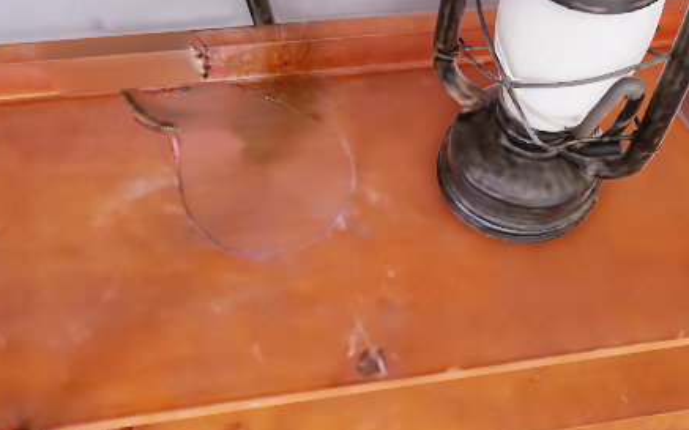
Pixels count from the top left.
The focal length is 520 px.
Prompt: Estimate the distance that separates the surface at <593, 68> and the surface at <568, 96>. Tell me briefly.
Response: Roughly 19 mm.

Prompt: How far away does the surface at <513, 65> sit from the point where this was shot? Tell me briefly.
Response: 252 mm, roughly.

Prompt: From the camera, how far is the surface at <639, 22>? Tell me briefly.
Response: Roughly 215 mm.

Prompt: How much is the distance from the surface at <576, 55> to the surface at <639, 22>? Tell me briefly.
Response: Estimated: 28 mm.

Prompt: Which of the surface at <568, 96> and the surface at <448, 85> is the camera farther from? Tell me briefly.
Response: The surface at <448, 85>.

